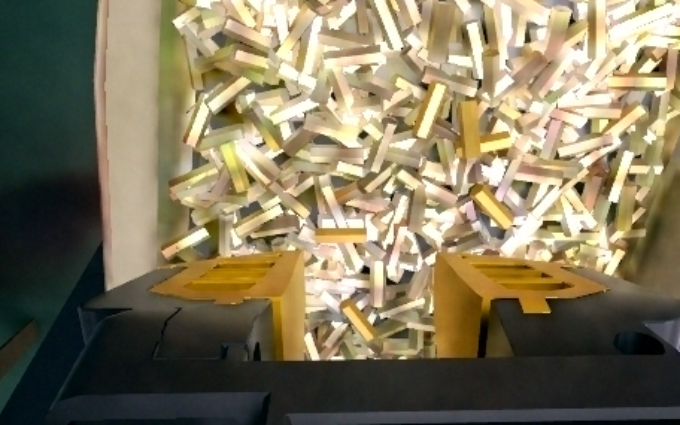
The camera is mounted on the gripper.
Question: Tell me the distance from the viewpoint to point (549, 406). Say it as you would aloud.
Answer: seven centimetres

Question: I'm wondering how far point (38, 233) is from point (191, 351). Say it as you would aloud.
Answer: one hundred six centimetres

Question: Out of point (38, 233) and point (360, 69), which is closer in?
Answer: point (360, 69)

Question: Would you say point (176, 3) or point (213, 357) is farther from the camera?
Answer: point (176, 3)

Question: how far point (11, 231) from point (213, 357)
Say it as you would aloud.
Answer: one hundred seven centimetres

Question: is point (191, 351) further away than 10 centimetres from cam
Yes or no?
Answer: no

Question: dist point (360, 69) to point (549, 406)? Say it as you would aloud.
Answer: eleven centimetres

